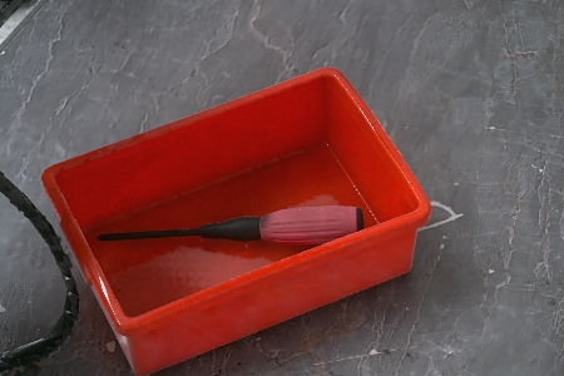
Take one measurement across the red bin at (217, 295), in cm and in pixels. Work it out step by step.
True span ≈ 20.4 cm
Edges: (82, 276), (399, 151)
Apparent span = √((399 − 82)² + (276 − 151)²) = 341 px
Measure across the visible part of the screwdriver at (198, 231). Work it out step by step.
True span ≈ 16.5 cm
Edges: (96, 238), (364, 222)
Apparent span = √((364 − 96)² + (238 − 222)²) = 268 px
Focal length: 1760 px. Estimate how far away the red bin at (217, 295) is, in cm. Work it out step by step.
Distance = focal length × true span ÷ apparent span = 1760 × 20.4 ÷ 341 = 105.3 cm
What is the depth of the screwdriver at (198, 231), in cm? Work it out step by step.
Distance = focal length × true span ÷ apparent span = 1760 × 16.5 ÷ 268 = 108.4 cm
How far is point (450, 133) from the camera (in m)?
1.143
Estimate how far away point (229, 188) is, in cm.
111.0
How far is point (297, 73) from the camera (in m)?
1.177
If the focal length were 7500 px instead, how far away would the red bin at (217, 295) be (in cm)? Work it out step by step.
Distance = focal length × true span ÷ apparent span = 7500 × 20.4 ÷ 341 = 448.7 cm
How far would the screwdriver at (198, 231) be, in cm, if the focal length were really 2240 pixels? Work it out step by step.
Distance = focal length × true span ÷ apparent span = 2240 × 16.5 ÷ 268 = 137.9 cm
